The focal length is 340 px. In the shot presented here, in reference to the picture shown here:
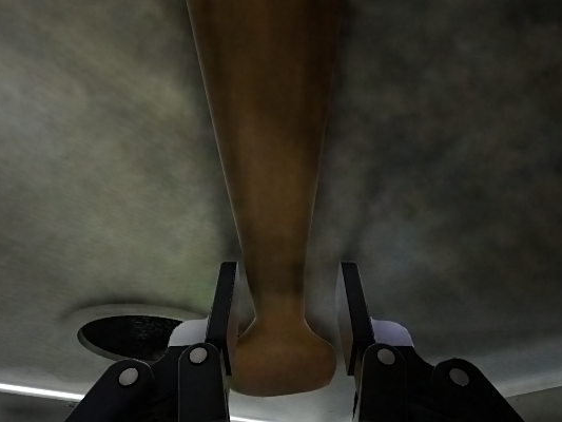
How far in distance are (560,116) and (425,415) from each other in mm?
88

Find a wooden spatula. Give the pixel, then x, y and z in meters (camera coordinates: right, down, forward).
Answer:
[263,99], at (-0.004, -0.024, 0.074)

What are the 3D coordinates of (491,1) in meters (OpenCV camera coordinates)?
(0.042, -0.042, 0.068)

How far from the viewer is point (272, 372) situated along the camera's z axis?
22.9cm

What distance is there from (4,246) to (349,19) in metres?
0.15

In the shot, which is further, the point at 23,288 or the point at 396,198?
the point at 23,288

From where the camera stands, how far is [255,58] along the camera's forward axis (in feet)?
0.22

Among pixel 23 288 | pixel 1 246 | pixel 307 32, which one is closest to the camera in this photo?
pixel 307 32

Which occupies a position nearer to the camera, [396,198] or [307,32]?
[307,32]

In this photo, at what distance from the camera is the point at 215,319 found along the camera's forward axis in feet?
0.37

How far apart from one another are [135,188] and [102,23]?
0.166ft

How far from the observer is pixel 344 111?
3.46 inches

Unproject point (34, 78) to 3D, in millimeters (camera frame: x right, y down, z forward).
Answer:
(-58, -31, 82)

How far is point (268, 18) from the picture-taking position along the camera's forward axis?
2.45 inches

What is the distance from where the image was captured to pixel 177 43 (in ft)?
0.25

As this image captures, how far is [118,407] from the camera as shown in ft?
0.29

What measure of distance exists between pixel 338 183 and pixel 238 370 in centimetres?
17.1

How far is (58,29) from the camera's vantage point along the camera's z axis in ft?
0.24
